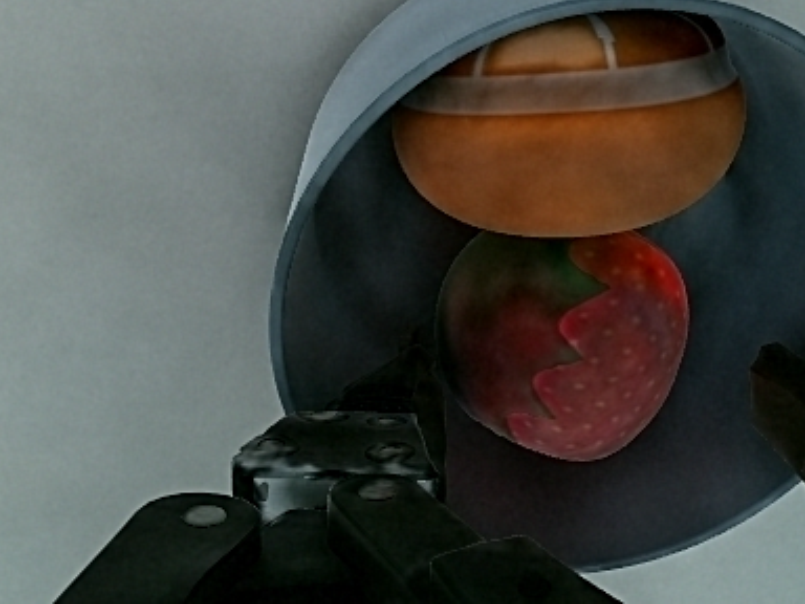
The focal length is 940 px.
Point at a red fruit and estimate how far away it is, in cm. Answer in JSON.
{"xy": [516, 303], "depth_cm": 16.7}
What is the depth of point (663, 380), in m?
0.181
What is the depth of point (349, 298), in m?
0.204
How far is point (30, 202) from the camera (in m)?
0.195
